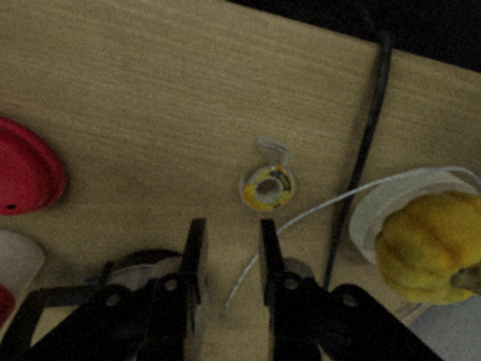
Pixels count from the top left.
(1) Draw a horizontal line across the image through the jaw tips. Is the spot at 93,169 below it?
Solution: Nope.
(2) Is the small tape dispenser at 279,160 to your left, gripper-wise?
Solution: Nope.
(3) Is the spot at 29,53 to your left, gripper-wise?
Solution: Yep.
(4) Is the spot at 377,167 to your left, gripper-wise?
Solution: Nope.
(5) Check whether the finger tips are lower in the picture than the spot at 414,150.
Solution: Yep.
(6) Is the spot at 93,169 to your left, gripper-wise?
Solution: Yep.
